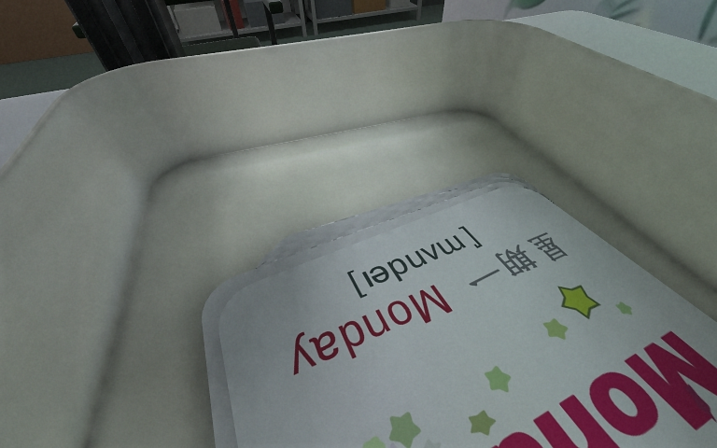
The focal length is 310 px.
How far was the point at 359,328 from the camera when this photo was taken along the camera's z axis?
7.0 cm

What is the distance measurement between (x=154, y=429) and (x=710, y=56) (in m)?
0.364

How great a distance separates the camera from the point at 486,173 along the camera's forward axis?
0.130 m

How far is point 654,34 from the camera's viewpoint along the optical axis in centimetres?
25.3

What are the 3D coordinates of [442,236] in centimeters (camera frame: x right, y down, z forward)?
(2.3, 0.4, 8.7)

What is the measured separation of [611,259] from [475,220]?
1.33 inches

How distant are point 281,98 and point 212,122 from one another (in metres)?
0.032

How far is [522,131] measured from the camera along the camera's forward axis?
5.77 inches

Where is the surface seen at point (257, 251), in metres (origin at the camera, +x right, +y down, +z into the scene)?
(-0.034, 0.009, 0.105)

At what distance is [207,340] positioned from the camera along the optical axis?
0.233ft

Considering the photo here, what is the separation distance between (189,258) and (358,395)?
2.95 inches

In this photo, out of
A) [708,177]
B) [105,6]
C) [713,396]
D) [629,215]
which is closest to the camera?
[713,396]

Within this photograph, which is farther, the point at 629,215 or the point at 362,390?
the point at 629,215

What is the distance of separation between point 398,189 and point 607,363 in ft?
0.270

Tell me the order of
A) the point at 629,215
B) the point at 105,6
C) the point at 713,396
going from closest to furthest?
the point at 713,396 < the point at 629,215 < the point at 105,6

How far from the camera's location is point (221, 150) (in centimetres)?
14.7

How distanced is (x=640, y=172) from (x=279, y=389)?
0.127m

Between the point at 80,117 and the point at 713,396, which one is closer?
the point at 713,396

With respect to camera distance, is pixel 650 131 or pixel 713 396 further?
pixel 650 131

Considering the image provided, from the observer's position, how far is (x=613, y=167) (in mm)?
111

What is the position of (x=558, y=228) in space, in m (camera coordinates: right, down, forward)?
(0.056, 0.001, 0.088)

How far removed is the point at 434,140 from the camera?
5.85 inches

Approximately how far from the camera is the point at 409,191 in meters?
0.123
